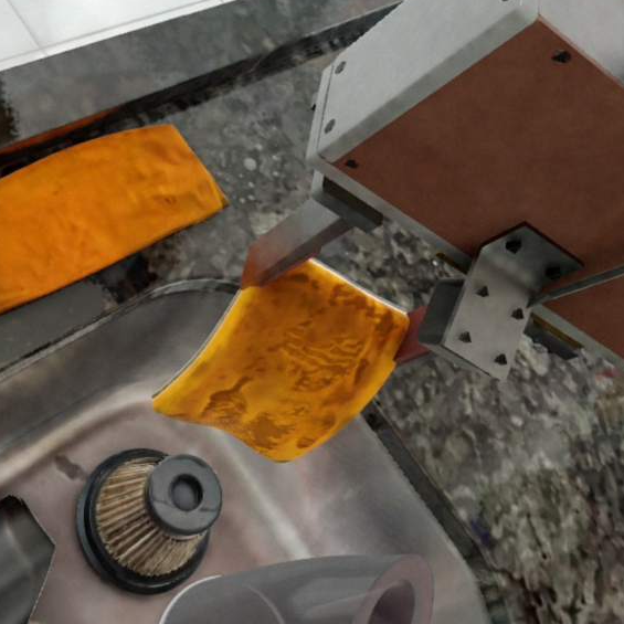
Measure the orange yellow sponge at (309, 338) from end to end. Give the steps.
Actual span ~ 8.8 cm
Edge pixels: (230, 434), (355, 283)
Span in pixels = sqrt((355 - 230)**2 + (434 - 283)**2) = 196 px
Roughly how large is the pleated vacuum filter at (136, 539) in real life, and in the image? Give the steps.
Actual span ~ 9.7 cm
Edge pixels: (120, 588), (167, 454)
Span in pixels = sqrt((167 - 120)**2 + (588 - 454)**2) = 142 px
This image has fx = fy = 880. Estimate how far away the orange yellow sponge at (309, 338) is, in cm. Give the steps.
Distance = focal length * actual span / span in pixels = 880 * 8.8 / 196 = 39.5 cm
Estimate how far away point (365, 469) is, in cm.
55.9
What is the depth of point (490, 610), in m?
0.513
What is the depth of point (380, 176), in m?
0.268
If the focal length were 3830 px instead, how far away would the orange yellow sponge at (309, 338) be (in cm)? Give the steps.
Distance = focal length * actual span / span in pixels = 3830 * 8.8 / 196 = 172.0 cm
